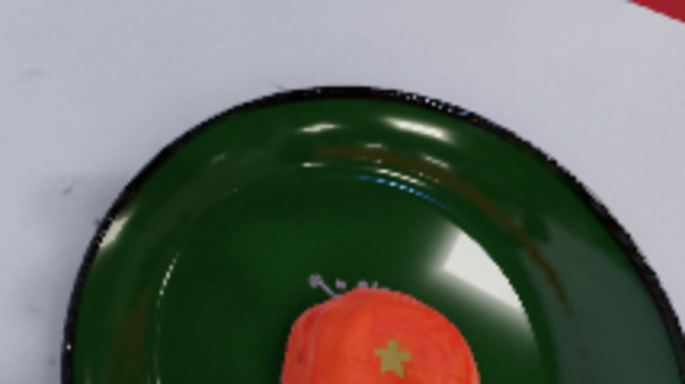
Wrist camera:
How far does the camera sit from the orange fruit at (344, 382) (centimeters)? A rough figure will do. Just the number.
14
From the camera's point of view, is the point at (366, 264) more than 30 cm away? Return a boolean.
false
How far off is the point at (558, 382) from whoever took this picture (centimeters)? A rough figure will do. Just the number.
22
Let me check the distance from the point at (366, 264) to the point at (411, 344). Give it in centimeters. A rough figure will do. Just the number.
7
